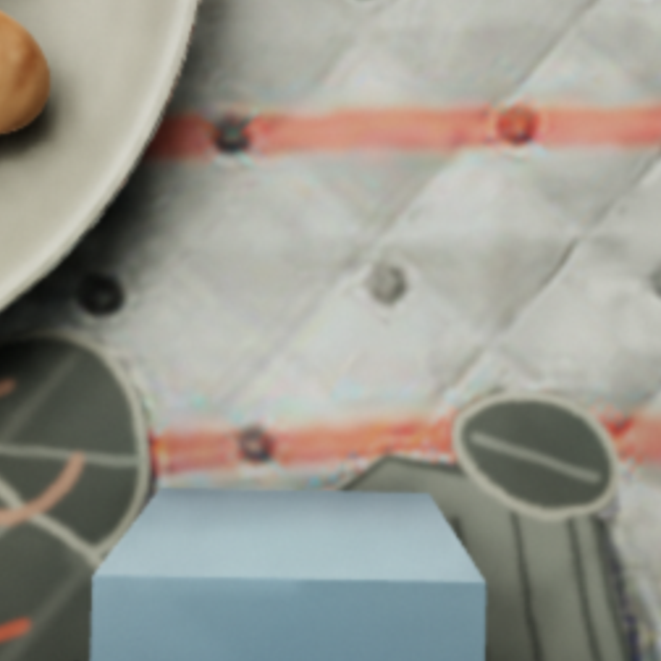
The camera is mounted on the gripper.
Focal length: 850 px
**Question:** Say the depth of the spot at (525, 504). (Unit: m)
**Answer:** 0.191 m

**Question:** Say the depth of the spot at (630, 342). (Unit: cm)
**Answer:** 19.0 cm

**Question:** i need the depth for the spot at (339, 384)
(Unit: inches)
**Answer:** 7.4 in

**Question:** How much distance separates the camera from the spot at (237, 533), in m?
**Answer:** 0.153 m

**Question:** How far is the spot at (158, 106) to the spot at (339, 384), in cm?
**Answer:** 7.0 cm

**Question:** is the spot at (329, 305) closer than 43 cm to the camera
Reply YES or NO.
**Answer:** YES

